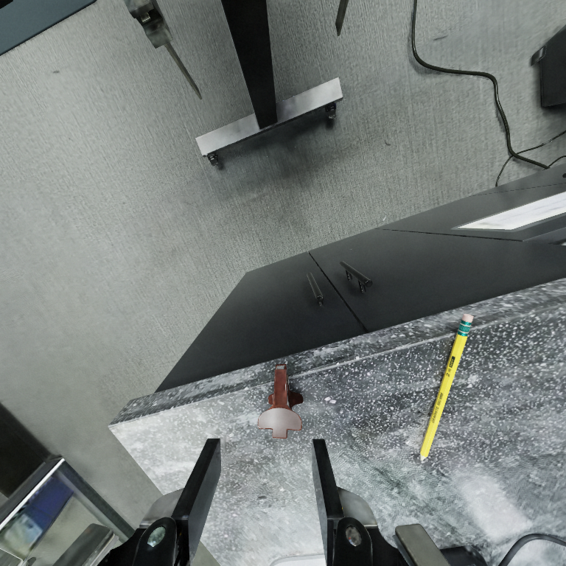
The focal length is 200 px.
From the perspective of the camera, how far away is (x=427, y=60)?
791mm

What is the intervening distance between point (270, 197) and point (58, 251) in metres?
1.16

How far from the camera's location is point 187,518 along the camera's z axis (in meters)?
0.07

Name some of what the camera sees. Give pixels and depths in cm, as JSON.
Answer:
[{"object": "black power cord", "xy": [505, 121], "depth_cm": 83.1}, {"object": "reddish-brown staple remover", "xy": [292, 420], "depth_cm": 16.6}, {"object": "yellow pencil", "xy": [432, 430], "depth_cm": 21.2}]

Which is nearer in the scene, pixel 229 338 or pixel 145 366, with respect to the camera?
pixel 229 338

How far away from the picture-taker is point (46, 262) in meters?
1.06

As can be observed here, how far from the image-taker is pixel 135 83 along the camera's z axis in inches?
32.54

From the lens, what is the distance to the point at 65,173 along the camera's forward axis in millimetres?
932

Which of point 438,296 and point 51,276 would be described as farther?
point 51,276

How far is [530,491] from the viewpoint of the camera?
25.0cm

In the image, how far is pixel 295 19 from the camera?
2.494 feet

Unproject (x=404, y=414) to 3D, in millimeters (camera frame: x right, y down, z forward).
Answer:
(133, 144, 215)

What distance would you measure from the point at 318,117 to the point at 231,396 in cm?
107.6

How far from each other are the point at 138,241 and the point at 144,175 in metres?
0.32

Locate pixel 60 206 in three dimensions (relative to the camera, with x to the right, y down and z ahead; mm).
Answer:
(-1106, -379, 977)

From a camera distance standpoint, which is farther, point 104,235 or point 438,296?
point 104,235

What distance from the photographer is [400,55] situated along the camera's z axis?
2.584 feet

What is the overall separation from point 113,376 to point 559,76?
103.63 inches
